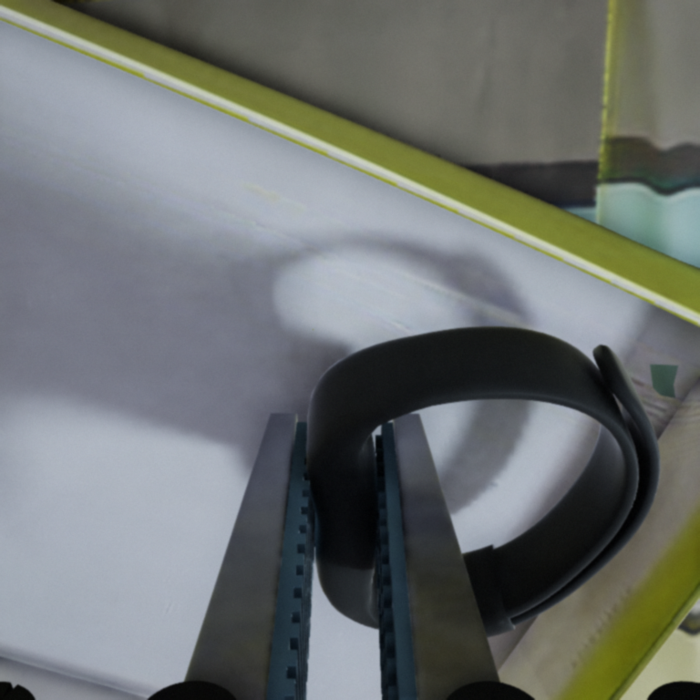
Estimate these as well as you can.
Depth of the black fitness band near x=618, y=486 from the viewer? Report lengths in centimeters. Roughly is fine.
14 centimeters
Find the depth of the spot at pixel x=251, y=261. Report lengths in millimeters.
153 millimeters
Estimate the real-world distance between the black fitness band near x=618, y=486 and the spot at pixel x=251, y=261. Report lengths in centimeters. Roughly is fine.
8 centimeters
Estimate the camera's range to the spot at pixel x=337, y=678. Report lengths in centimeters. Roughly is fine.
20 centimeters
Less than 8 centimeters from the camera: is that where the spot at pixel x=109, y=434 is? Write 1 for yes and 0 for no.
0
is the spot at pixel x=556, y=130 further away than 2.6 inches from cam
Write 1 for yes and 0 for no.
1
